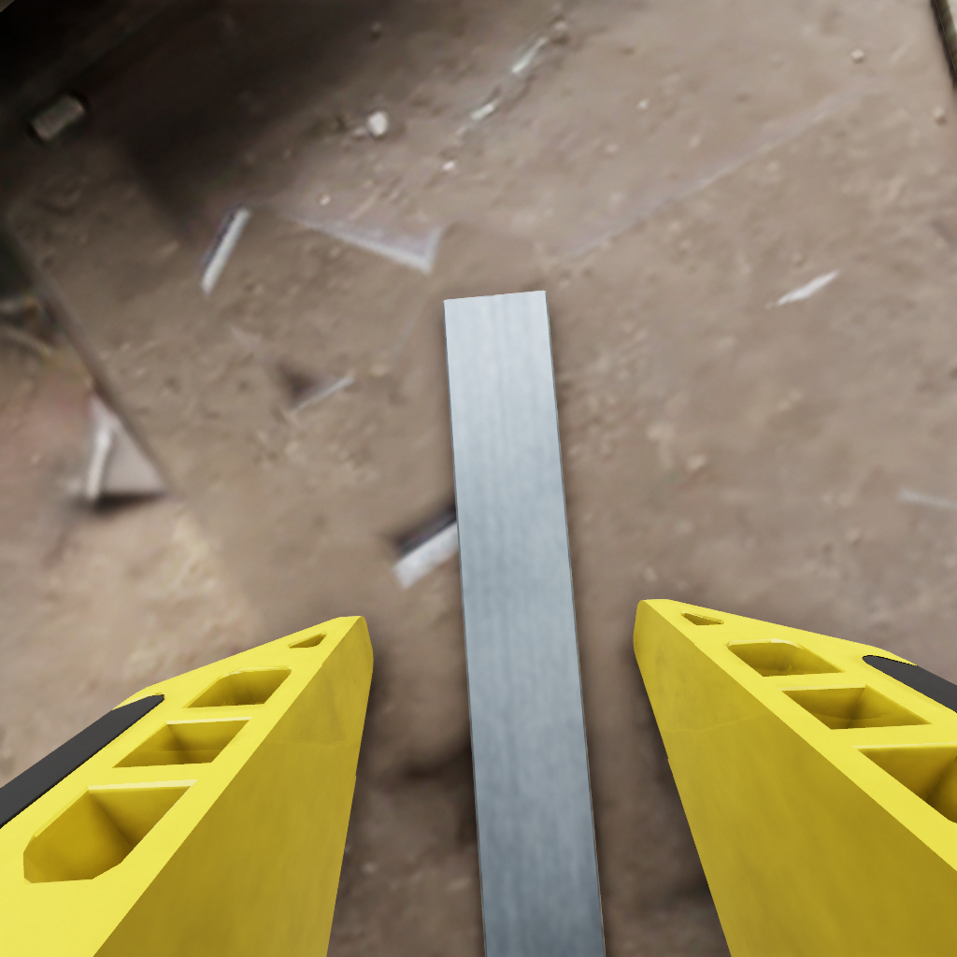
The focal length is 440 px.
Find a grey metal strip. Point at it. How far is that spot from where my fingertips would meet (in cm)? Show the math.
Where the fingertips would meet: at (502, 629), depth ≈ 9.3 cm
Grey metal strip: at (495, 342), depth ≈ 9.9 cm
Ahead = object depth − fingertip depth = 9.9 − 9.3 = 0.6 cm
Right of the fingertips ≈ -0.1 cm
Down from the fingertips ≈ -6.3 cm
Total distance = √(ahead² + right² + down²) = √(0.6² + (-0.1)² + (-6.3)²) = 6.3 cm
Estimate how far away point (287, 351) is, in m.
0.106
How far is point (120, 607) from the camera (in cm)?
10.2
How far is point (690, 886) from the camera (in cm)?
9.0
